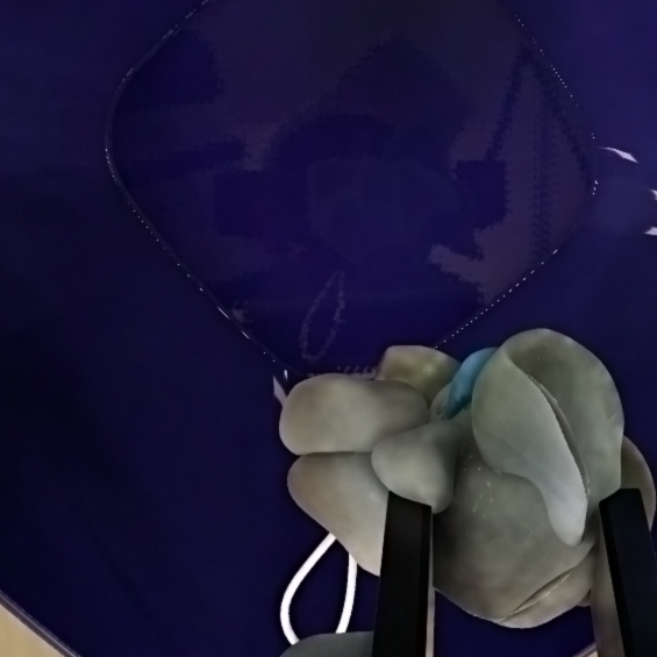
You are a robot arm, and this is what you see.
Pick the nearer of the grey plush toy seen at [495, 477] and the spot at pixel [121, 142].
The grey plush toy seen at [495, 477].
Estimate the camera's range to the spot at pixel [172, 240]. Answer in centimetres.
26.6 centimetres.
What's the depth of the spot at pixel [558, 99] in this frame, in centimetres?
25.4 centimetres.
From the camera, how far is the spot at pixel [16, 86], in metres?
0.237 metres.
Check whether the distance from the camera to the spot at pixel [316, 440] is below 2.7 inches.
No.
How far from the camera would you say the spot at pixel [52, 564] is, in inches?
8.7 inches.
